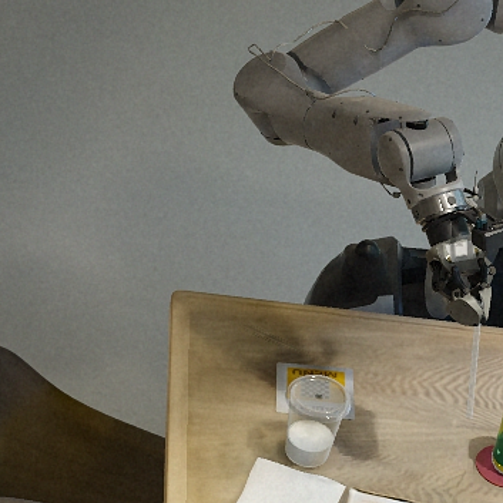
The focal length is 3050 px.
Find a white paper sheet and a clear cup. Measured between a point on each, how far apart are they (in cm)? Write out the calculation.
White paper sheet: at (279, 489), depth ≈ 426.3 cm
Clear cup: at (304, 435), depth ≈ 426.7 cm
Difference in the image plane ≈ 8.3 cm
Depth difference = 426.7 - 426.3 = 0.4 cm
Straight-line distance = √(difference in the image plane² + depth difference²) = √(8.3² + 0.4²) = 8.3 cm
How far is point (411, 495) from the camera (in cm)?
430.6
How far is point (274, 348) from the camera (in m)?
4.50
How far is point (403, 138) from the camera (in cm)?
412.1
